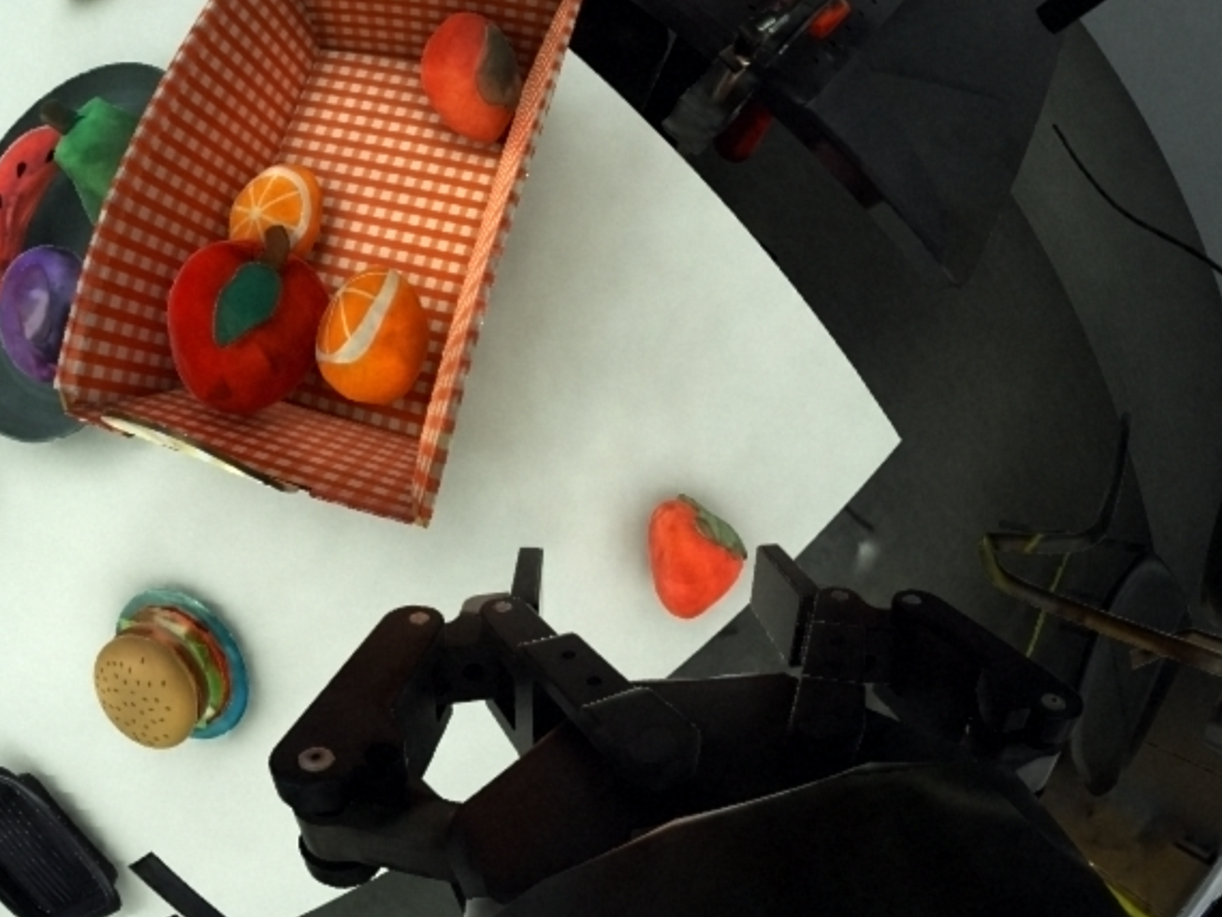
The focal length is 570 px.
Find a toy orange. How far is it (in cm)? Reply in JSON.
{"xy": [359, 318], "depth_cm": 23.1}
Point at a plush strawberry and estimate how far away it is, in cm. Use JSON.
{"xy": [701, 550], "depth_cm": 24.7}
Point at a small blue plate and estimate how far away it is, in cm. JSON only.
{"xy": [237, 673], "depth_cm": 27.4}
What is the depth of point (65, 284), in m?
0.22
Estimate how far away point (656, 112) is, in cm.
84.2
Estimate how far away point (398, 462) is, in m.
0.24
